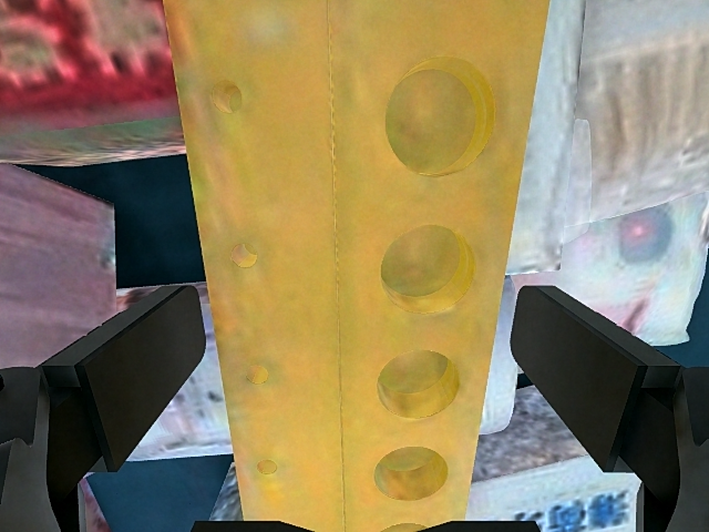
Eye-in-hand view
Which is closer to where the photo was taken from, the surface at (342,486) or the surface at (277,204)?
the surface at (277,204)
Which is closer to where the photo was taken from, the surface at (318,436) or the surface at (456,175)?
the surface at (456,175)
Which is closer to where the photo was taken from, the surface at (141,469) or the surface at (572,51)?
the surface at (572,51)
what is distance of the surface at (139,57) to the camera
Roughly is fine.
3 inches
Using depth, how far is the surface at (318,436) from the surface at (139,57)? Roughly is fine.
4 inches
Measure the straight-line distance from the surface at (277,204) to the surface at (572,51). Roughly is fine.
4 inches
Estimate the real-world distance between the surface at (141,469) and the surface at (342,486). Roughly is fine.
6 inches
